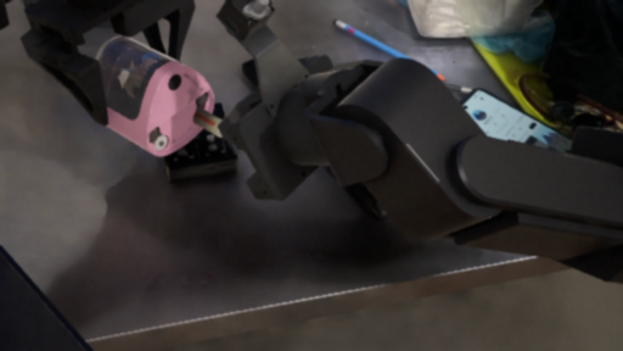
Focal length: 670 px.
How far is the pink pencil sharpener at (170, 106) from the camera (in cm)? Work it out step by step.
Physical size ≈ 7.9 cm
Endpoints: (128, 138), (206, 80)
Apparent size = √((206 - 128)² + (138 - 80)²) = 97 px
Depth = focal length × physical size / apparent size = 670 × 7.9 / 97 = 54.6 cm
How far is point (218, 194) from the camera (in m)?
0.648
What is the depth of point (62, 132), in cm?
67.6
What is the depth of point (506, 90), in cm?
78.2
